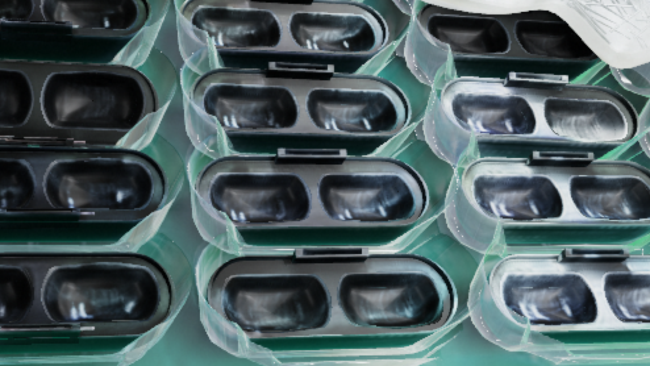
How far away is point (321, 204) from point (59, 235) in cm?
7.1

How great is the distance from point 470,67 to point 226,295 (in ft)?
0.398

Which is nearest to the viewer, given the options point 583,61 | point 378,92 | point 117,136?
point 117,136

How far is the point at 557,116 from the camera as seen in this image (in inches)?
12.31

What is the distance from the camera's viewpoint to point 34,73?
0.846 ft

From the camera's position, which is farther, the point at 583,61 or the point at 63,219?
the point at 583,61

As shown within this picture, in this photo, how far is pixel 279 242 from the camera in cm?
26.5

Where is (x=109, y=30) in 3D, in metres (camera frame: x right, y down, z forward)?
(-0.063, -0.045, 0.278)

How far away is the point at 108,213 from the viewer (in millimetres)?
245

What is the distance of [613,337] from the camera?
26.8 centimetres

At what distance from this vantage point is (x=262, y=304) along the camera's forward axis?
0.814ft

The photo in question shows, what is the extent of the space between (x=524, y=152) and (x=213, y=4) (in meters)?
0.107

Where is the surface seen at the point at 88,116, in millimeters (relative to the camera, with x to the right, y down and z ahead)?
(-67, -19, 268)

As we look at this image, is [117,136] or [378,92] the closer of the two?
[117,136]

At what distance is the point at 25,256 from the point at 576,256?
0.148 metres

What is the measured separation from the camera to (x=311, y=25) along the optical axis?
307mm

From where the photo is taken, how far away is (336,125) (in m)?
0.289

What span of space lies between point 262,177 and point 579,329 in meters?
0.095

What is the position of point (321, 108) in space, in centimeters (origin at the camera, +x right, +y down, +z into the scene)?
(-0.1, -2.2, 29.0)

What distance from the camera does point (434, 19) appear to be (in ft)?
1.039

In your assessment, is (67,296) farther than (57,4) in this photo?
No

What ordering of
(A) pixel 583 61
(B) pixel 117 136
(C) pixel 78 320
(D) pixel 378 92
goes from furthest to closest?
(A) pixel 583 61
(D) pixel 378 92
(B) pixel 117 136
(C) pixel 78 320

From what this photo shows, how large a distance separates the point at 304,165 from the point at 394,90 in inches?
1.68
